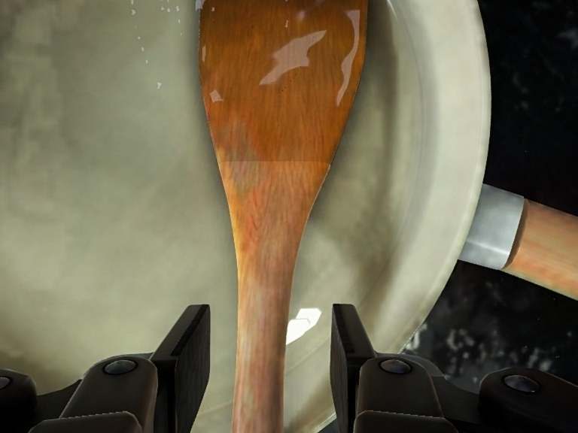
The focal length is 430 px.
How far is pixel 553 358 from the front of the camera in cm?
20.3

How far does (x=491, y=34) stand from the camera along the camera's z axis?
219 millimetres

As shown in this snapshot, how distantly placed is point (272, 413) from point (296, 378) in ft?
0.125

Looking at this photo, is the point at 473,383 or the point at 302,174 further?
the point at 473,383

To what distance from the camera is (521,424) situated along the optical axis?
0.061m

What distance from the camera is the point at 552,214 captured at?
0.156 m

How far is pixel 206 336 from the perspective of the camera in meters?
0.113

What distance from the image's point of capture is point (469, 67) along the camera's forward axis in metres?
0.159

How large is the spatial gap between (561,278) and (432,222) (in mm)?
48

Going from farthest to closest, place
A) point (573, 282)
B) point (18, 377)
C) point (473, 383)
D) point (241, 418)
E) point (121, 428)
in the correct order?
1. point (473, 383)
2. point (573, 282)
3. point (241, 418)
4. point (18, 377)
5. point (121, 428)

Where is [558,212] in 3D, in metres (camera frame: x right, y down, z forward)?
(0.099, -0.002, 0.157)

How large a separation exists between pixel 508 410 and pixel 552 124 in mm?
197

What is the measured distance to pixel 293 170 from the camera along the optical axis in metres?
0.171

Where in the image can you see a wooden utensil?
(301, 119)

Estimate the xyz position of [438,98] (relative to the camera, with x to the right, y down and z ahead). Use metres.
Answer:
(0.062, -0.049, 0.177)

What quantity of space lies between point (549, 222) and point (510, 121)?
0.080 metres

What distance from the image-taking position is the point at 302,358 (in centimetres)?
17.4

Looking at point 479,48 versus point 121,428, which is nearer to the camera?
point 121,428
